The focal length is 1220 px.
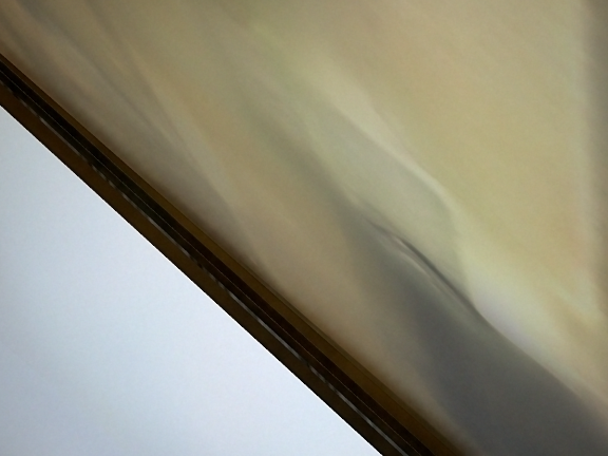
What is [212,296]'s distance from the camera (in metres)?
1.585

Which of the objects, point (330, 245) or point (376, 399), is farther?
point (376, 399)

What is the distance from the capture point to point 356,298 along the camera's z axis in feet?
3.774

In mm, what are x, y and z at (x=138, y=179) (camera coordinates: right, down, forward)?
(-228, -66, 1697)

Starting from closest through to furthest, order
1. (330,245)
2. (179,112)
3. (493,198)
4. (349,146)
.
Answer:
(493,198), (349,146), (330,245), (179,112)

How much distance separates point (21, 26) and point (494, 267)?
0.918m

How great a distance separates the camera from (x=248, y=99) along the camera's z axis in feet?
2.909

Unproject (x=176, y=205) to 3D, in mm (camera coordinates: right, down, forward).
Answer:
(-169, -30, 1633)

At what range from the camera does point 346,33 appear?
621mm

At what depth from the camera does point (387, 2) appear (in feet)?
1.802

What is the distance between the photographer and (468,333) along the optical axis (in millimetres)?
911

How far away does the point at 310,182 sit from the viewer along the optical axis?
36.71 inches

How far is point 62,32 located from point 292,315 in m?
0.474

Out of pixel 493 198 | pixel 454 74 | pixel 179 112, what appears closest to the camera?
pixel 454 74

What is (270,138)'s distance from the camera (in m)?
0.926

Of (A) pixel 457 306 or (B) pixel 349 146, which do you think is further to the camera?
(A) pixel 457 306

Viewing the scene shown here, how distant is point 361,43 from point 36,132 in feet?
4.048

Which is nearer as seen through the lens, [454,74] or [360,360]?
[454,74]

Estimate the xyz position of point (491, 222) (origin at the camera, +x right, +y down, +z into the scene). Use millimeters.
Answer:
(104, -3, 671)

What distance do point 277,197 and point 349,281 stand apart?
4.14 inches

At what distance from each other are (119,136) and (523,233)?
98.0 cm

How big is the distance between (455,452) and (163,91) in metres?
0.568

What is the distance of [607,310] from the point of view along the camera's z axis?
0.634 meters
